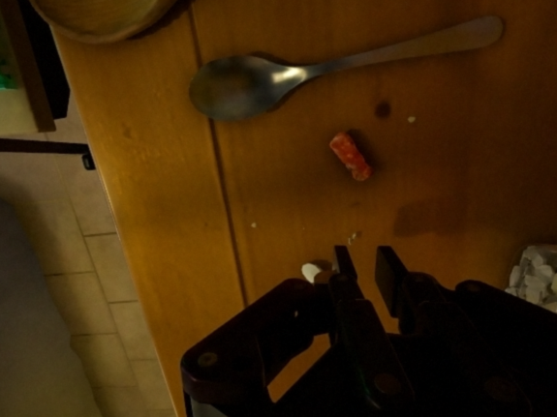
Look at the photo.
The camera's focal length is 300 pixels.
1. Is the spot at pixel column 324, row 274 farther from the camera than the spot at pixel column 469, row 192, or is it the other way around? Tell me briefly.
Probably the spot at pixel column 469, row 192.
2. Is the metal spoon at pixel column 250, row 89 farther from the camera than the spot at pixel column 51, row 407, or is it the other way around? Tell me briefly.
Probably the spot at pixel column 51, row 407.
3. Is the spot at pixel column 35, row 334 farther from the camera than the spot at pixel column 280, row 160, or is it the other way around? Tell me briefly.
Probably the spot at pixel column 35, row 334.
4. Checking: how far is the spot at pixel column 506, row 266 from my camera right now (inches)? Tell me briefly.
Maybe 7.9 inches.
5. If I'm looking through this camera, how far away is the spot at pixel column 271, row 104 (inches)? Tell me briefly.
Roughly 7.0 inches from the viewpoint.
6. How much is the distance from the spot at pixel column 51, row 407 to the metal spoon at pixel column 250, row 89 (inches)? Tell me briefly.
Straight line: 66.4 inches.
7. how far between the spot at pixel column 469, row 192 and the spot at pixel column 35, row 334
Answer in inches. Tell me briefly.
About 63.4 inches, straight-line.
